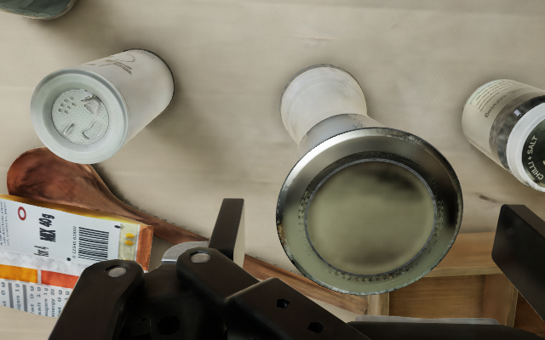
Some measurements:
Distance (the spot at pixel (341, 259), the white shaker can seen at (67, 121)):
157 millimetres.
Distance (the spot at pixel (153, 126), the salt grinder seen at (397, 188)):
235 millimetres.
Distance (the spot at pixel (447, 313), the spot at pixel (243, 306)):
352 millimetres.
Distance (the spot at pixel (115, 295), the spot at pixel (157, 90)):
210 millimetres.
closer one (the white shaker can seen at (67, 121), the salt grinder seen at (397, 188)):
The salt grinder.
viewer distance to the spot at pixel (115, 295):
95 millimetres.
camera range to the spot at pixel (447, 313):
387 millimetres.
